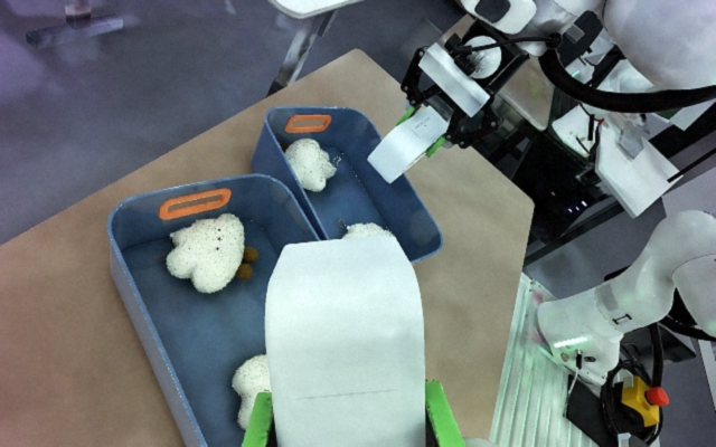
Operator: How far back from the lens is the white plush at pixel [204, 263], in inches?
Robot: It's about 16.8 in away.
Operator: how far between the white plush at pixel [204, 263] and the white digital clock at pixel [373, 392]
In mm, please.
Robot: 354 mm or so.
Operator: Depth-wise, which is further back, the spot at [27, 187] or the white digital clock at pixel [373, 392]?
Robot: The spot at [27, 187] is the farther one.
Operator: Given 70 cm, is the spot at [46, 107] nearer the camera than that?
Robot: nope
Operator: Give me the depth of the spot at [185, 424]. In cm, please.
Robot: Roughly 33.9 cm from the viewpoint.
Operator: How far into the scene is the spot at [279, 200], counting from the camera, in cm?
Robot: Close to 49.7 cm.
